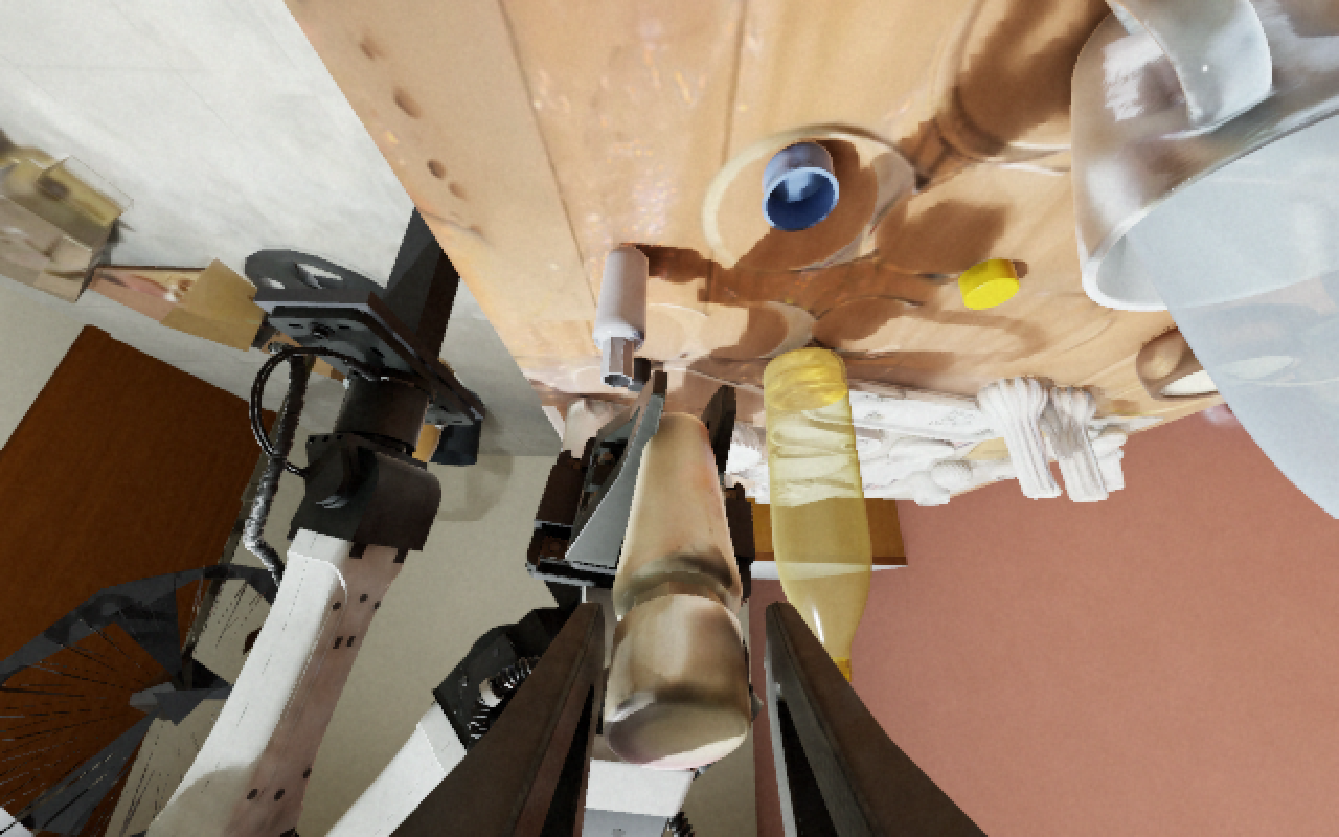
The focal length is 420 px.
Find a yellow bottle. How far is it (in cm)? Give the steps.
Position in the image: (806, 559)
Edges: (772, 522), (865, 509)
Apparent span = √((865 - 772)² + (522 - 509)²) = 94 px
Actual span ≈ 6.4 cm
Depth = focal length × actual span / apparent span = 420 × 6.4 / 94 = 28.6 cm
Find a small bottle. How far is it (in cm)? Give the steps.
Position in the image: (624, 310)
Edges: (617, 386), (622, 247)
Apparent span = √((622 - 617)² + (386 - 247)²) = 139 px
Actual span ≈ 8.2 cm
Depth = focal length × actual span / apparent span = 420 × 8.2 / 139 = 24.8 cm
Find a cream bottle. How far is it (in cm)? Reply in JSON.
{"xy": [664, 517], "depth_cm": 10.5}
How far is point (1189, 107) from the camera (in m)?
0.102
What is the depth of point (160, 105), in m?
0.973
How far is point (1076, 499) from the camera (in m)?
0.372
